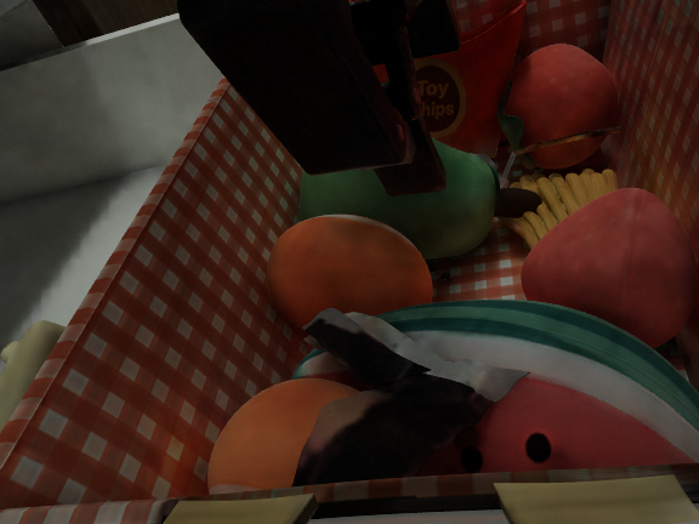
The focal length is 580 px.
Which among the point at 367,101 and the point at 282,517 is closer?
the point at 282,517

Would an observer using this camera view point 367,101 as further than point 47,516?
Yes

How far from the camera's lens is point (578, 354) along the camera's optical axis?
0.472 feet

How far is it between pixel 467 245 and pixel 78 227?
29.4 cm

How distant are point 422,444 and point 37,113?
409 millimetres

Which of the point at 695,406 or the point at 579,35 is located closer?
the point at 695,406

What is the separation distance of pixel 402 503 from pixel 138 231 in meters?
0.118

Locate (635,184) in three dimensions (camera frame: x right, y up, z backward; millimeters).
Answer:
(116, 31, -230)

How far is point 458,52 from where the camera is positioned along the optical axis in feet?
0.835

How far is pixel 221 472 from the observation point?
0.140 metres

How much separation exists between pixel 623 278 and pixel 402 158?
71 mm

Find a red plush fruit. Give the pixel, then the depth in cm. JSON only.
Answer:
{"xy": [563, 107], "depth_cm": 24.3}

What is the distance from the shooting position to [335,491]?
0.293 feet

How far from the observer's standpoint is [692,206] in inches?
6.88

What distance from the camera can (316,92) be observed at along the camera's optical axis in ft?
0.411

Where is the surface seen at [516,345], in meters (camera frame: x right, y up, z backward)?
(0.044, -0.022, -0.149)

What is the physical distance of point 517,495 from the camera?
0.076m

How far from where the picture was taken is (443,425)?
0.444 feet
